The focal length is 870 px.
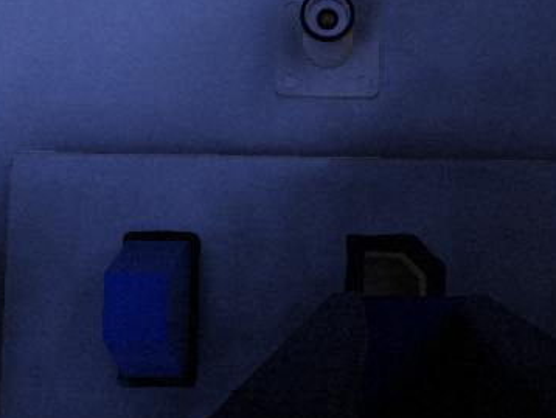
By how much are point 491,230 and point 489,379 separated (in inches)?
2.00

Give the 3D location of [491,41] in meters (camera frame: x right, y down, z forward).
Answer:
(0.037, -0.029, 0.149)

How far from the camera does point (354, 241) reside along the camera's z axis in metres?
0.137

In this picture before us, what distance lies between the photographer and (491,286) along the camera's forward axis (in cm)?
13.5

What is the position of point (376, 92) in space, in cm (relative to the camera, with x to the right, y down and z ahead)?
(1.7, -2.0, 14.8)

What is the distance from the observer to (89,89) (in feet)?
0.500

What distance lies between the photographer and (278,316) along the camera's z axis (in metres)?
0.137

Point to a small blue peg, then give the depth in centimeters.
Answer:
[157,327], 12.1 centimeters

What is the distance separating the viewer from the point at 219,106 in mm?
151

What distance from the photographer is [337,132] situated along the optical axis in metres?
0.149

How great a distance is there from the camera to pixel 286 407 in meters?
0.074

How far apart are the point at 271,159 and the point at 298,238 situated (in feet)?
0.044

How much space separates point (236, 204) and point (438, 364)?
0.160ft

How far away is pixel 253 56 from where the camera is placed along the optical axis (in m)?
0.151
